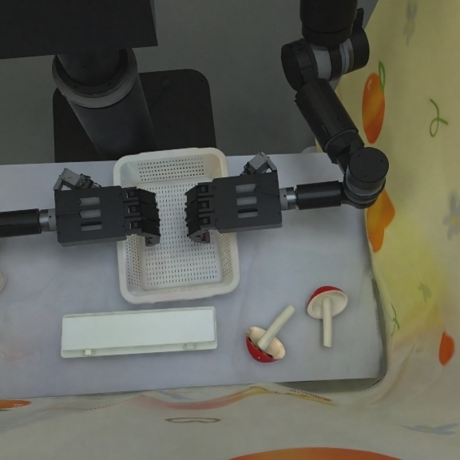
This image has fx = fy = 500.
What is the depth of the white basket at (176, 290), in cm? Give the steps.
Physical size ≈ 35.6 cm
Edges: (165, 150), (182, 300)
Apparent size = √((182 - 165)² + (300 - 150)²) = 151 px
Distance = focal length × physical size / apparent size = 500 × 35.6 / 151 = 117.9 cm
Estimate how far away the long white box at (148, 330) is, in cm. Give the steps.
Physical size ≈ 33.9 cm
Edges: (61, 336), (216, 327)
Apparent size = √((216 - 61)² + (336 - 327)²) = 155 px
Distance = focal length × physical size / apparent size = 500 × 33.9 / 155 = 109.4 cm
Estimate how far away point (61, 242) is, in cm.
95.8
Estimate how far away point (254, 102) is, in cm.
214.6
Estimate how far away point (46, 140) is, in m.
2.070
